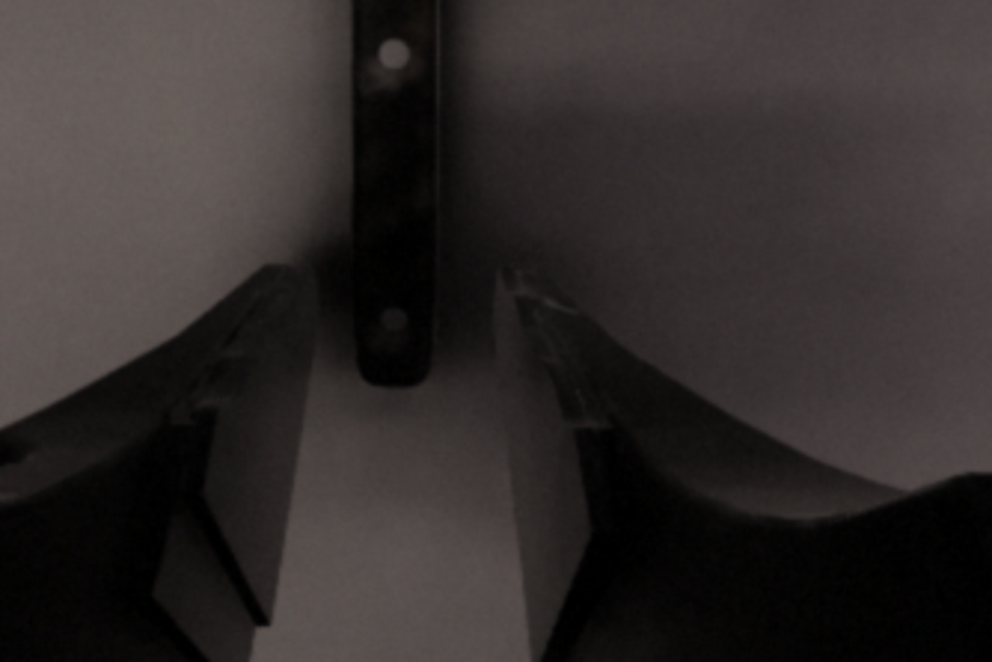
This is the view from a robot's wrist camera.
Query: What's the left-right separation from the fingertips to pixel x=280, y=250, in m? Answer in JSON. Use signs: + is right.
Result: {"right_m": -0.022}
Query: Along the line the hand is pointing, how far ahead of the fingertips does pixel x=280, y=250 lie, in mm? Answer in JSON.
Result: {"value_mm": 8}
